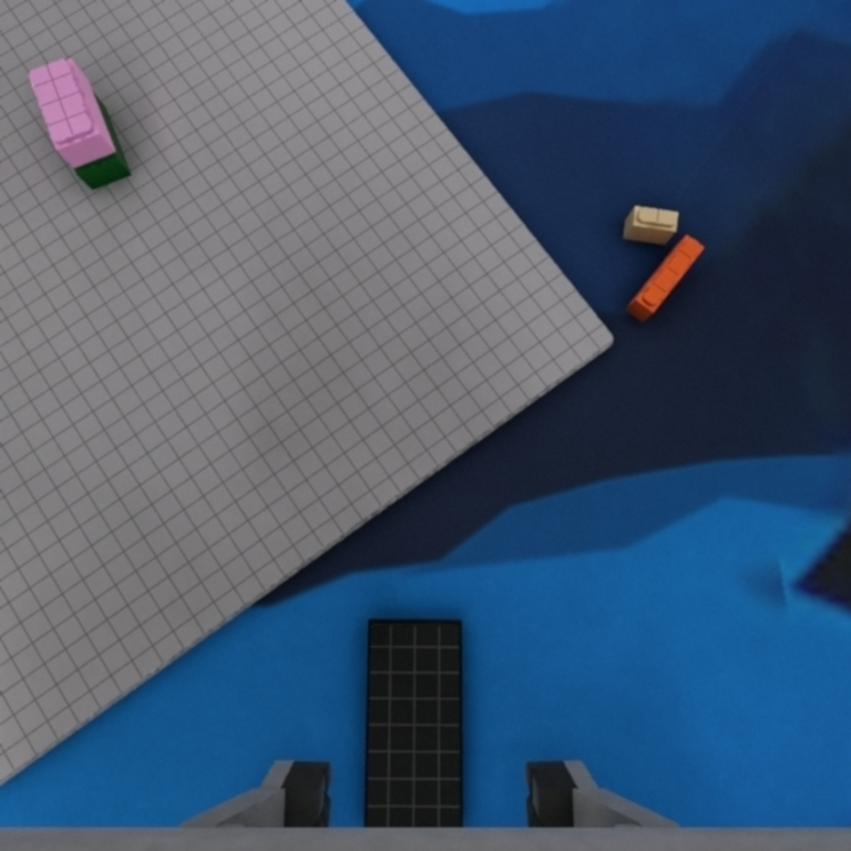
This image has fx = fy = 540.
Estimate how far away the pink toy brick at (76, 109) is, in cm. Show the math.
Real size ≈ 1.9 cm
Edge pixels: (45, 121), (96, 102)
Apparent size = sqrt((96 - 45)^2 + (121 - 102)^2) = 54 px
Distance = focal length * real size / apparent size = 540 * 1.9 / 54 = 19.0 cm
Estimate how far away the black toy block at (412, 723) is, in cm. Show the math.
Real size ≈ 3.2 cm
Edge pixels: (365, 723), (462, 723)
Apparent size = 462 - 365 = 97 px
Distance = focal length * real size / apparent size = 540 * 3.2 / 97 = 17.8 cm
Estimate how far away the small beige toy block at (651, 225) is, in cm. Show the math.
Real size ≈ 1.8 cm
Edge pixels: (625, 221), (675, 229)
Apparent size = sqrt((675 - 625)^2 + (229 - 221)^2) = 51 px
Distance = focal length * real size / apparent size = 540 * 1.8 / 51 = 19.1 cm
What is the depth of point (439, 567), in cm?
18.7
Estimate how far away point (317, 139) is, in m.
0.206
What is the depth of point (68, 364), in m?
0.193
